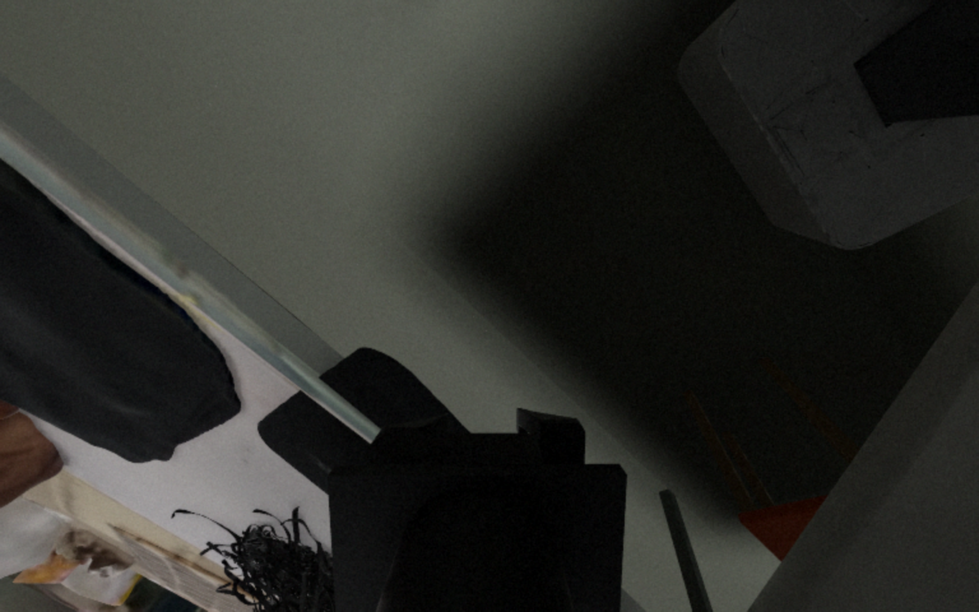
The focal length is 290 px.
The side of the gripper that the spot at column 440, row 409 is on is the left.
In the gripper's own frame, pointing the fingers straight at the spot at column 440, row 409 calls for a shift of 43 millimeters to the left and 25 millimeters down.
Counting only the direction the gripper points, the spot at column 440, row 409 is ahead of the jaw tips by 68 millimeters.
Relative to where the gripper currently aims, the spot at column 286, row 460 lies 279 millimeters to the left and 153 millimeters down.
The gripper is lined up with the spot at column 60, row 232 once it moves 383 millimeters to the left and 140 millimeters up.
